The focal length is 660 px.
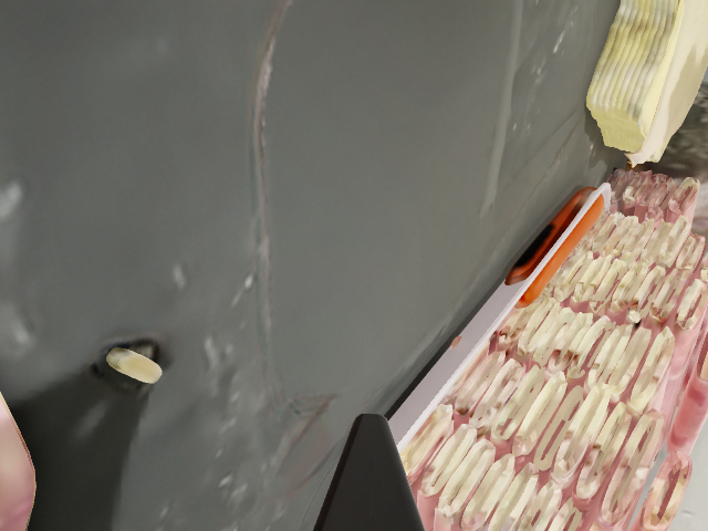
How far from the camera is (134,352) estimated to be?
0.597ft

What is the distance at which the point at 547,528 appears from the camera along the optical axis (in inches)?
13.40

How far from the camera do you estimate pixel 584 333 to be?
41.7 cm

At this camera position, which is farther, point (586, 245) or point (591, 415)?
point (586, 245)

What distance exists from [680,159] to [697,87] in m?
0.090

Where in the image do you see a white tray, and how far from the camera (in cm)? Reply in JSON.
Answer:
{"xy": [402, 422], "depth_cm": 35.5}

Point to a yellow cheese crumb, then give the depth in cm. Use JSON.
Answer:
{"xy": [125, 364], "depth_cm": 17.8}

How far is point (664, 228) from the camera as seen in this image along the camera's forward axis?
503 mm

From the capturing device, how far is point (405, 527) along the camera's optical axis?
0.079 metres

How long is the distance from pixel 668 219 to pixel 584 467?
285 millimetres

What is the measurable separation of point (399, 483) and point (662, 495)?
32.4 cm

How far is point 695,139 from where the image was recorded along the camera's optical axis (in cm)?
60.4

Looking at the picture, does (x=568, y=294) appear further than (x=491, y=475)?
Yes

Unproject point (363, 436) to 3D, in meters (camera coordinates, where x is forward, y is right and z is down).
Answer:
(0.098, 0.001, 0.025)

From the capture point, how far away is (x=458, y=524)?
34.3 centimetres

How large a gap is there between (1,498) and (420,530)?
0.123m

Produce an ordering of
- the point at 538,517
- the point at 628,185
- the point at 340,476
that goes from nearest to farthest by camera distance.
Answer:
1. the point at 340,476
2. the point at 538,517
3. the point at 628,185

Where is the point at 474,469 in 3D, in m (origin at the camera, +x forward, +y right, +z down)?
(0.353, 0.065, 0.110)

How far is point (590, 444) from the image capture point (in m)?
0.365
